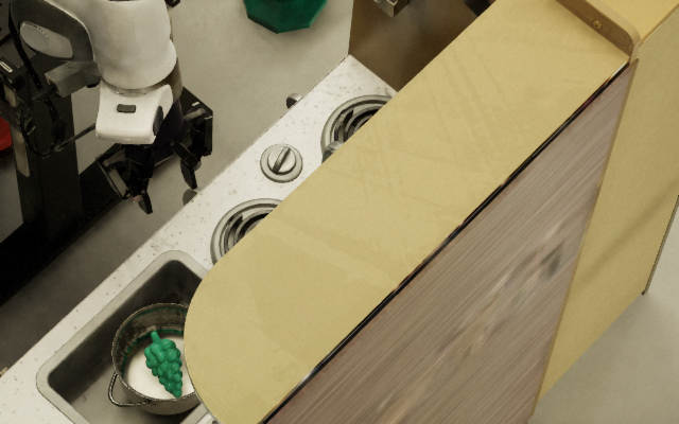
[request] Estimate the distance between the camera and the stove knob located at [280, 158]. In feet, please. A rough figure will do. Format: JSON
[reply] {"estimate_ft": 10}
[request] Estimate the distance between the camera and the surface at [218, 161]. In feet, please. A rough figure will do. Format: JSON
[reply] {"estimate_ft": 12}
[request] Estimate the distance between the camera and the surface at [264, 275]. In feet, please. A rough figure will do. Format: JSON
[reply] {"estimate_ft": 8}
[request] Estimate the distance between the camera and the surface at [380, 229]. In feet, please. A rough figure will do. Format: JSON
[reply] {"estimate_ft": 8}
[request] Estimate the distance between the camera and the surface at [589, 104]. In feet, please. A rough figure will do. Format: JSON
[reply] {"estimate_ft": 9}
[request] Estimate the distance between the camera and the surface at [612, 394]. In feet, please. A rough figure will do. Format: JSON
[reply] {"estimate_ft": 12}
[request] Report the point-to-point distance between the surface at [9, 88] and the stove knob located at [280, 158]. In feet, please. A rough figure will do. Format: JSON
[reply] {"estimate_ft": 1}
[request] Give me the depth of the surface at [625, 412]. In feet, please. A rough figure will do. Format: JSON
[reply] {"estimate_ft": 12}
